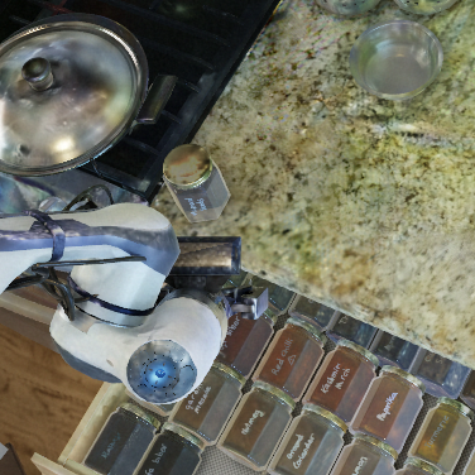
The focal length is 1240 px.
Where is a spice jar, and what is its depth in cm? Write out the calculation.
Position in the image: (315, 445)
Edges: (283, 439), (332, 465)
Span in pixels = √((332 - 283)² + (465 - 439)²) = 55 px
Real span ≈ 7.5 cm
Distance = focal length × real span / span in pixels = 1240 × 7.5 / 55 = 169.1 cm
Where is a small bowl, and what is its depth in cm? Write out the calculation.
Position in the image: (375, 57)
Edges: (348, 60), (443, 60)
Span in pixels = 443 - 348 = 95 px
Real span ≈ 13.8 cm
Distance = focal length × real span / span in pixels = 1240 × 13.8 / 95 = 180.1 cm
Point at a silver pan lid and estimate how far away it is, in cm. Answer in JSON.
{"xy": [48, 109], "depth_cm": 171.0}
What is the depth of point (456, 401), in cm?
165.5
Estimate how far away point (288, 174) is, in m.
1.769
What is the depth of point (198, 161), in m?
1.682
